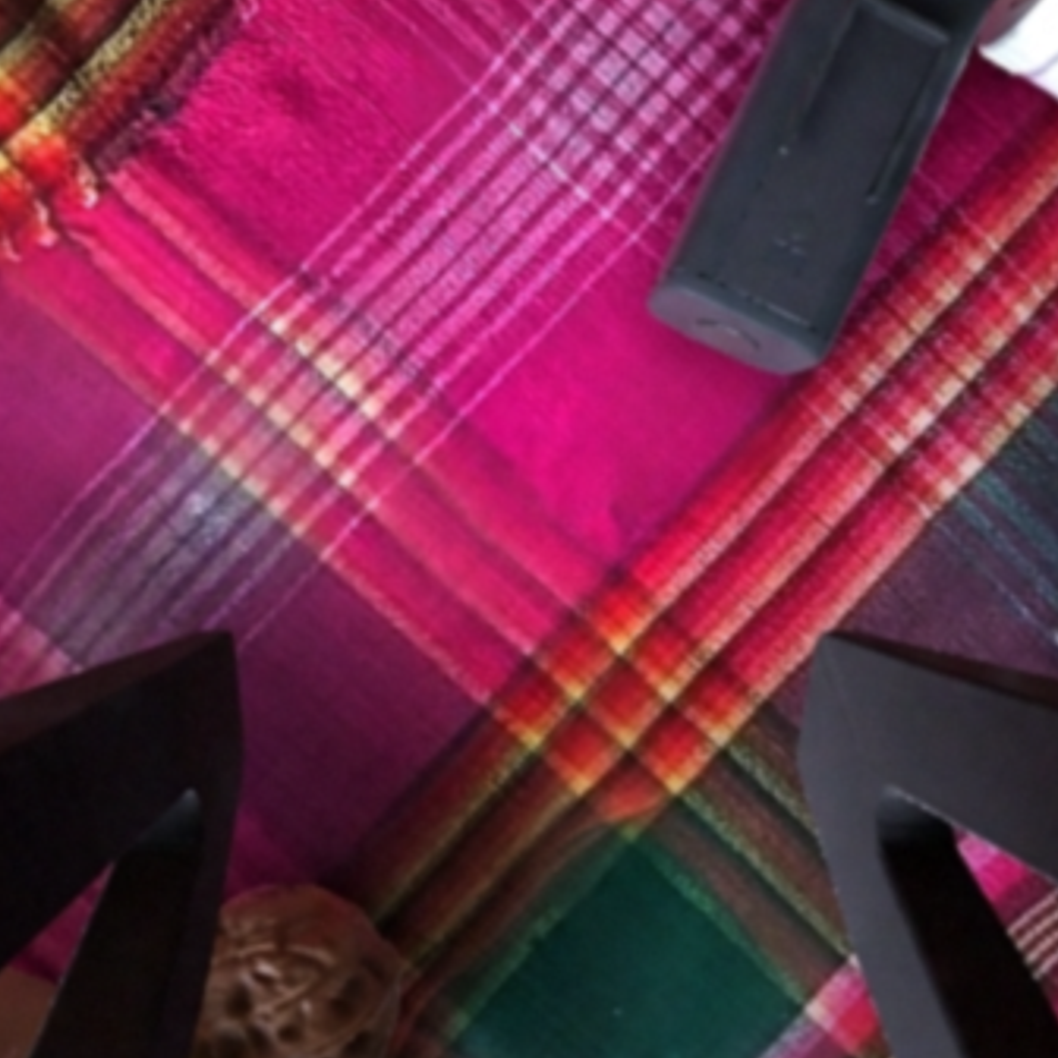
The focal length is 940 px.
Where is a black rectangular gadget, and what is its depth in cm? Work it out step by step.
Position in the image: (744, 247)
Edges: (758, 65), (925, 146)
Apparent size = sqrt((925 - 758)**2 + (146 - 65)**2) = 186 px
Real size ~ 2.5 cm
Depth = focal length * real size / apparent size = 940 * 2.5 / 186 = 12.6 cm
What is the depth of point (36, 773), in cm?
4.4
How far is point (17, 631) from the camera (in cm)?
14.5
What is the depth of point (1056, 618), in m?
0.149
